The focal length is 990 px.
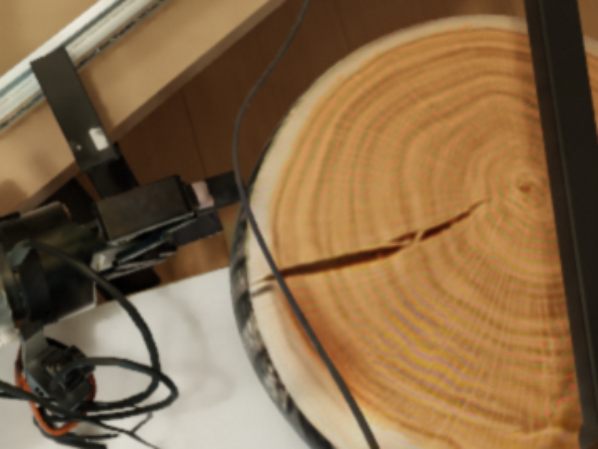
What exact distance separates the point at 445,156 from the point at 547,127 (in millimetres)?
228

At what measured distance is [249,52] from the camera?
1.595 metres

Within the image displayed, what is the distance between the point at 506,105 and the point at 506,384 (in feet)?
0.649

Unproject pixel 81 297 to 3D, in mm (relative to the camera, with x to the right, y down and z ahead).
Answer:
(-145, 49, 655)

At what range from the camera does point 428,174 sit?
701 mm

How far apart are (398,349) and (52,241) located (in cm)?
24.1

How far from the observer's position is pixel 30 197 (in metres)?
0.766

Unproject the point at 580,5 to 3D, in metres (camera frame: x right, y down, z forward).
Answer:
(0.462, -0.360, 1.654)

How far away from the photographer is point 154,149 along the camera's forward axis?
155.0 centimetres

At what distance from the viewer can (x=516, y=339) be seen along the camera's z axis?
0.680m

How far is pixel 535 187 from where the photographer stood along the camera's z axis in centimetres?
70.4

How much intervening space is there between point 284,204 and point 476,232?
135 mm

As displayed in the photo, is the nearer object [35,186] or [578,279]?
[578,279]

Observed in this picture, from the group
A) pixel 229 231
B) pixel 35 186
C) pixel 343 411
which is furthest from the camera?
pixel 229 231

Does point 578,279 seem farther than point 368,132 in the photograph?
No

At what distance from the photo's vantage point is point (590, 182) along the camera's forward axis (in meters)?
0.461

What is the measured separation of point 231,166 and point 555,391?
944 mm

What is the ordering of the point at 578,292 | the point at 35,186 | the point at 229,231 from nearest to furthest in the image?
1. the point at 578,292
2. the point at 35,186
3. the point at 229,231

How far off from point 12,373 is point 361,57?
351 millimetres

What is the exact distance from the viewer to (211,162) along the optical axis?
61.11 inches

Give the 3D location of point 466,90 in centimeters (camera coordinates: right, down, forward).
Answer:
(12.0, -9.6, 71.7)

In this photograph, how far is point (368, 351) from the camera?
2.207ft

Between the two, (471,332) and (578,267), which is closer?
(578,267)
